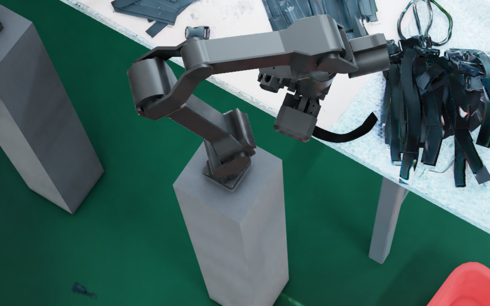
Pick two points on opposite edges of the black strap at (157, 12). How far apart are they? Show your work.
Real size ≈ 10.0 cm
Opposite edges: (127, 5), (176, 17)
Size in pixels = √((176 - 127)² + (17 - 5)²) = 50 px
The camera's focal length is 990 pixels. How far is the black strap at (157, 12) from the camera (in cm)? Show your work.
Distance from the camera = focal length × real size / size in pixels = 990 × 10.0 / 50 = 198.0 cm
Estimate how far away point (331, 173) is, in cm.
252.2
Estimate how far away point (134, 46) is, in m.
2.71
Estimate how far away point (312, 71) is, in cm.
143.8
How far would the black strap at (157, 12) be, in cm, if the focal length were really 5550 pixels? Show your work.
Distance from the camera = focal length × real size / size in pixels = 5550 × 10.0 / 50 = 1110.0 cm
